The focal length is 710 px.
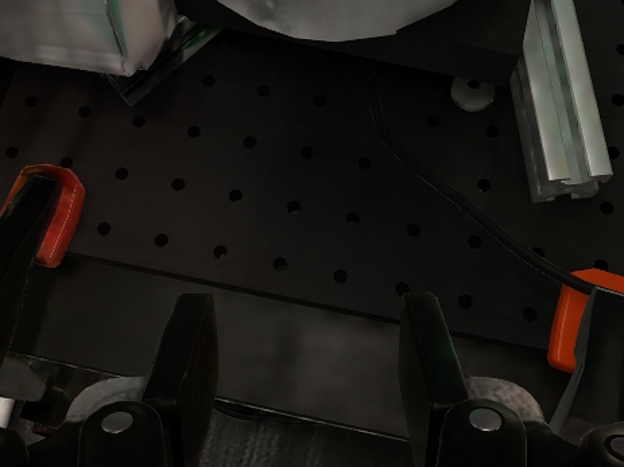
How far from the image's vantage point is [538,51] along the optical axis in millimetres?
284

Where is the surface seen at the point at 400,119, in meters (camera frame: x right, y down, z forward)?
(0.039, -0.050, 0.306)

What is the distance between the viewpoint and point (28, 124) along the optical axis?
12.38 inches

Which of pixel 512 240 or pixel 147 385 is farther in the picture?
pixel 512 240

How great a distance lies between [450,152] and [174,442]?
0.700ft

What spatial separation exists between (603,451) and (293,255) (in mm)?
200

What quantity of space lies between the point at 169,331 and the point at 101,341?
0.587 ft

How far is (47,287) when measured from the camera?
0.305 metres

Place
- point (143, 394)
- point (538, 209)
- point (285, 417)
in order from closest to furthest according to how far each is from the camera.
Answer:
point (143, 394) < point (538, 209) < point (285, 417)

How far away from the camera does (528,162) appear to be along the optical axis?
29.0 cm

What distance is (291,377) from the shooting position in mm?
288

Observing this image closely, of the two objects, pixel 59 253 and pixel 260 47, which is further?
pixel 260 47

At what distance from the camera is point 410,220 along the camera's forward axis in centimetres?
29.3

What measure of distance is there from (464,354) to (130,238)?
146mm

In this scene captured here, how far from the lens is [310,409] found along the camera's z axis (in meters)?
0.284

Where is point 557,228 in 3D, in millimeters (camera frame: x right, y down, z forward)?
(101, -2, 288)

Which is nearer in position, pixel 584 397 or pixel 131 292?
pixel 584 397

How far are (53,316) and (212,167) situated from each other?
0.303 feet

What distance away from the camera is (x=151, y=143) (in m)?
0.309

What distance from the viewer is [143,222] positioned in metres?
0.298

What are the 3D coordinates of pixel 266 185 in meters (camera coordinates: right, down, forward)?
(-0.019, -0.021, 0.300)

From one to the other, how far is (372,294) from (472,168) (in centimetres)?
6.9

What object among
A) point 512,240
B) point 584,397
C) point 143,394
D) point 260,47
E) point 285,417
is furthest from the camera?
point 285,417
